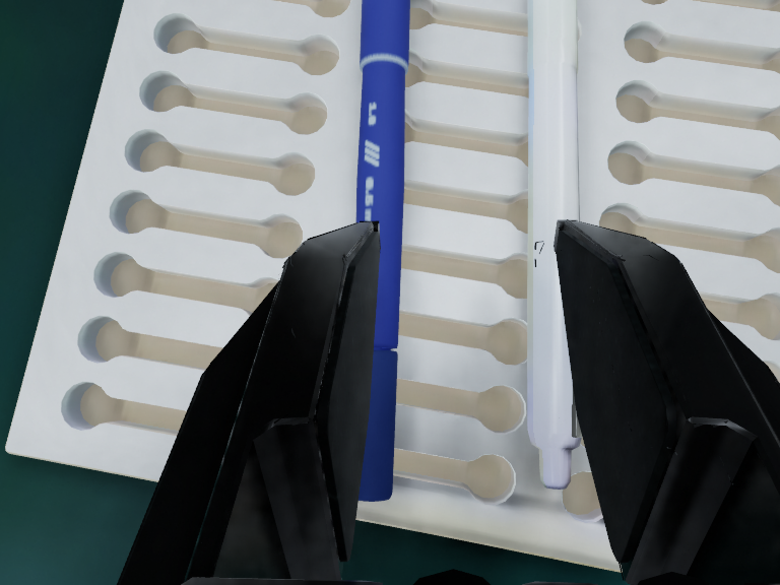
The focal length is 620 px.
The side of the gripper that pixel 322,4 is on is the left.
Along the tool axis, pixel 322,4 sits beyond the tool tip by 8.8 centimeters.
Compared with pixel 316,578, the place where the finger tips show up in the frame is higher.
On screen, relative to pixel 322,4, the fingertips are lower.
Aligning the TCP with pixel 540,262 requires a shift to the right.
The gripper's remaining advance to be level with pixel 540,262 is 2.3 centimeters.
